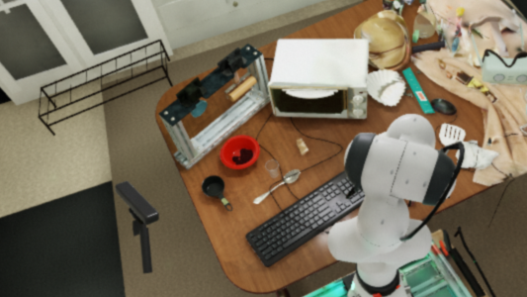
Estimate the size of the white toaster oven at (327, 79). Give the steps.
Real span ≈ 34.3 cm
Edge pixels: (270, 79), (367, 79)
Span in pixels = 367 − 270 = 97 px
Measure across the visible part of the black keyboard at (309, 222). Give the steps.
Real span ≈ 13.9 cm
Edge pixels: (295, 202), (317, 234)
Span in pixels = √((317 − 295)² + (234 − 202)²) = 39 px
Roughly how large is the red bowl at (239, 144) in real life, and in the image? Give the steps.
Real span ≈ 14.8 cm
Edge pixels: (220, 158), (258, 145)
Span in pixels = √((258 − 220)² + (158 − 145)²) = 40 px
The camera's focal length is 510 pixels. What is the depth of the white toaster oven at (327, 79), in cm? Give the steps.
Depth = focal length × real span ÷ span in pixels = 510 × 34.3 ÷ 97 = 180.3 cm
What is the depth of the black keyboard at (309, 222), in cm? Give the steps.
Depth = focal length × real span ÷ span in pixels = 510 × 13.9 ÷ 39 = 181.8 cm
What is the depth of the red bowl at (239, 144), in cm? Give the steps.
Depth = focal length × real span ÷ span in pixels = 510 × 14.8 ÷ 40 = 188.7 cm
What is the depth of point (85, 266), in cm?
264.5
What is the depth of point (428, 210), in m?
1.720
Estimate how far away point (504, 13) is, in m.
2.114
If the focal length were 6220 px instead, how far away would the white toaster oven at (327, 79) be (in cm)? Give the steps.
Depth = focal length × real span ÷ span in pixels = 6220 × 34.3 ÷ 97 = 2199.4 cm
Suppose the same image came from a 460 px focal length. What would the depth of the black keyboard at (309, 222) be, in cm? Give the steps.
Depth = focal length × real span ÷ span in pixels = 460 × 13.9 ÷ 39 = 163.9 cm
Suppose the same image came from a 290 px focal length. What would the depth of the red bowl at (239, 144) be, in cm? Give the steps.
Depth = focal length × real span ÷ span in pixels = 290 × 14.8 ÷ 40 = 107.3 cm
